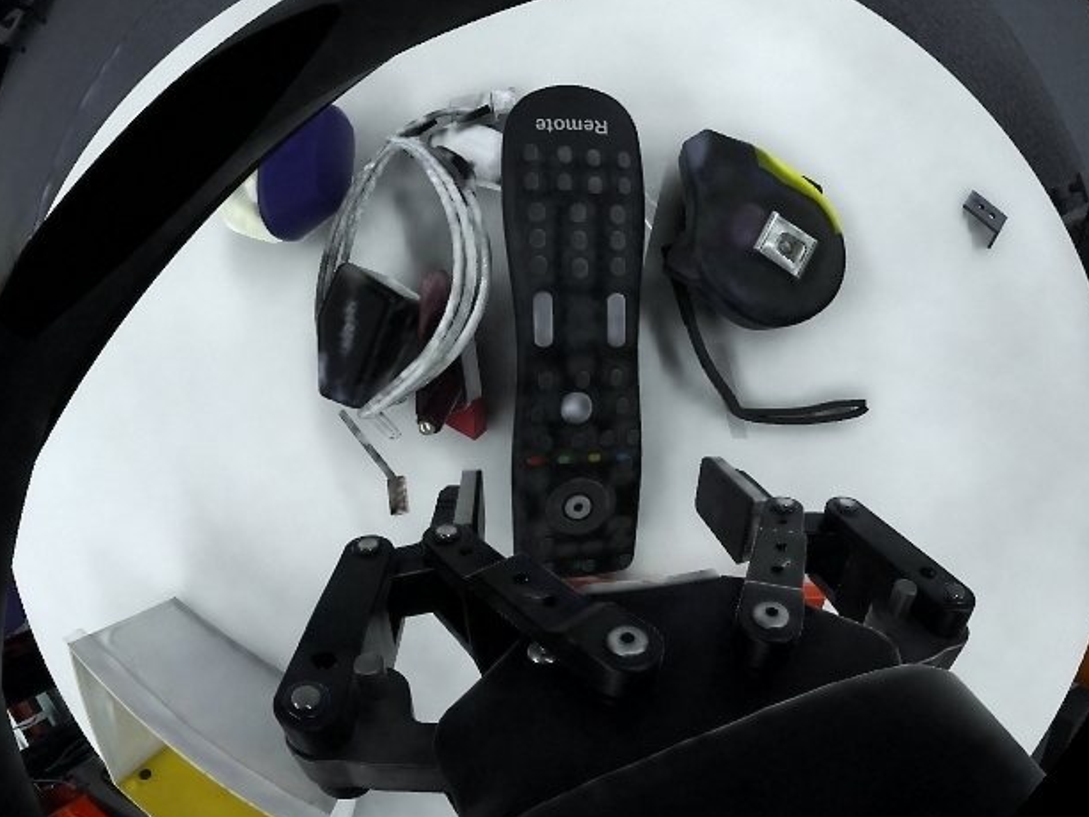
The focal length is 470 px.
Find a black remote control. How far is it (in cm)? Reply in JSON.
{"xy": [548, 157], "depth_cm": 15.1}
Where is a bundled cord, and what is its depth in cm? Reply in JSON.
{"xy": [368, 343], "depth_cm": 17.3}
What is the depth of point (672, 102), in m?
0.198
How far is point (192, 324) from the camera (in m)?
0.251
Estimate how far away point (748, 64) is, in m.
0.190
